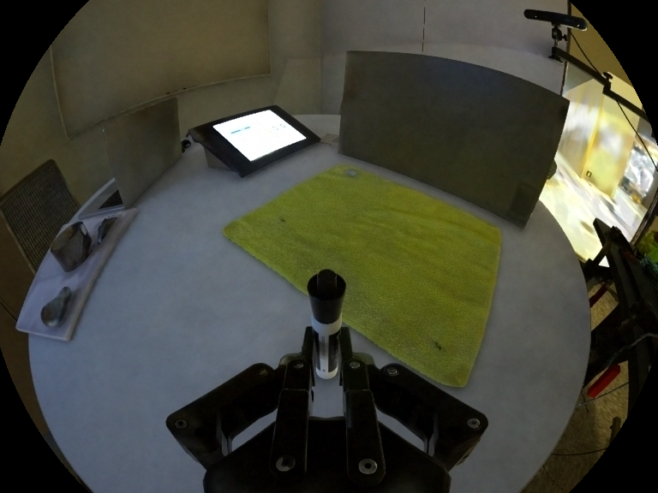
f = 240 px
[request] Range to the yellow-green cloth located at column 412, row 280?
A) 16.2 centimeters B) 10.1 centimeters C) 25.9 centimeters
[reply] C
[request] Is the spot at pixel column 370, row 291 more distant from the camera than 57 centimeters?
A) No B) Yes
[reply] A
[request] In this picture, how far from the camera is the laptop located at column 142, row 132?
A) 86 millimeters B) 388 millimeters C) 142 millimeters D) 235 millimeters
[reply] B
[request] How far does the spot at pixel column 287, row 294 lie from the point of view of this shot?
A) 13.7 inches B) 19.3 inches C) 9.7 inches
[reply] C
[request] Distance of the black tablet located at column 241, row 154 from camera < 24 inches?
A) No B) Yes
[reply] B
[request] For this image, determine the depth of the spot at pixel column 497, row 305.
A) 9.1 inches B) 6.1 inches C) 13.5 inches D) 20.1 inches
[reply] A
